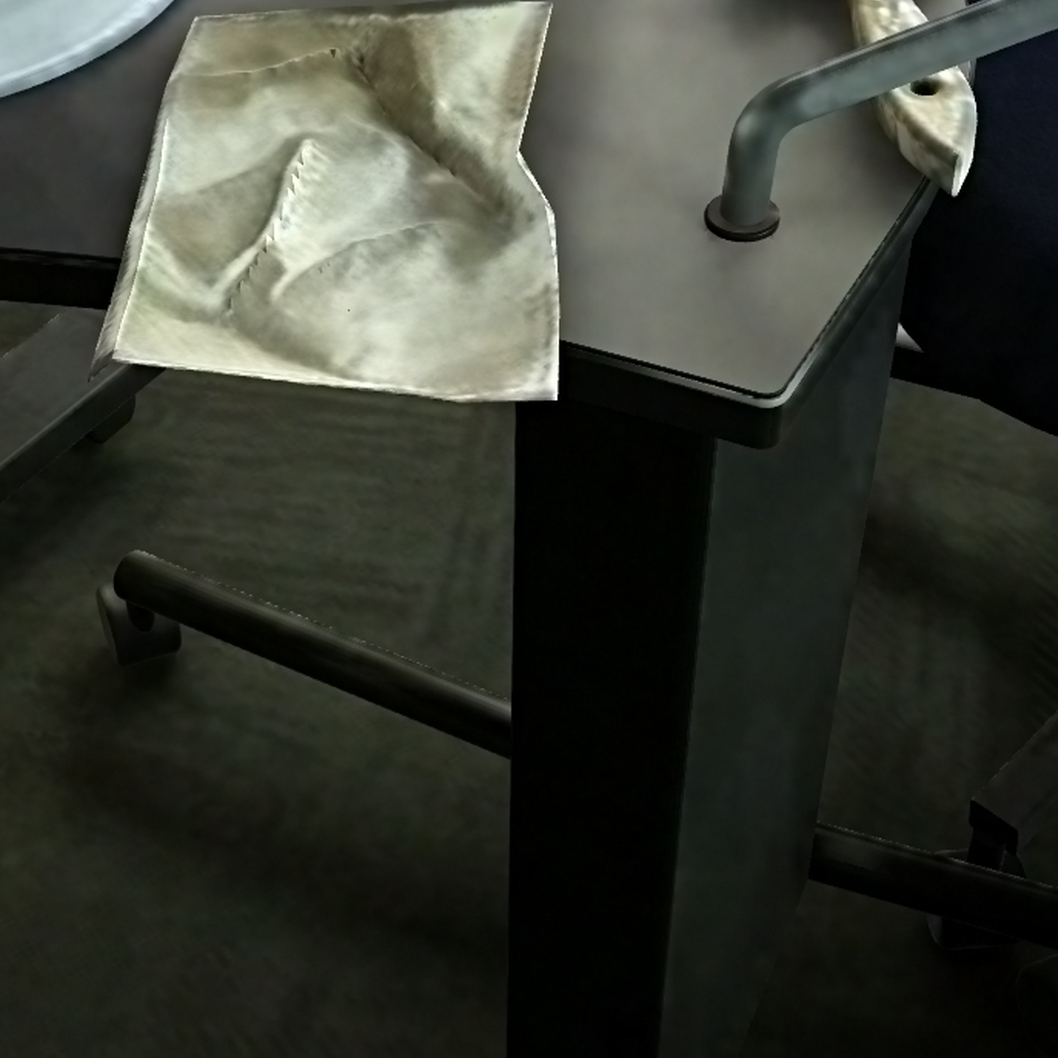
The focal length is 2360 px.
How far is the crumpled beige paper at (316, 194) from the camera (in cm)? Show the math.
Physical size ≈ 10.1 cm
Endpoints: (140, 188), (548, 203)
Apparent size = sqrt((548 - 140)^2 + (203 - 188)^2) = 408 px
Distance from the camera = focal length * physical size / apparent size = 2360 * 10.1 / 408 = 58.4 cm
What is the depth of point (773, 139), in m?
0.57
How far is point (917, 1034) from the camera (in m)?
1.23
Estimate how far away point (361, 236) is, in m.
0.58
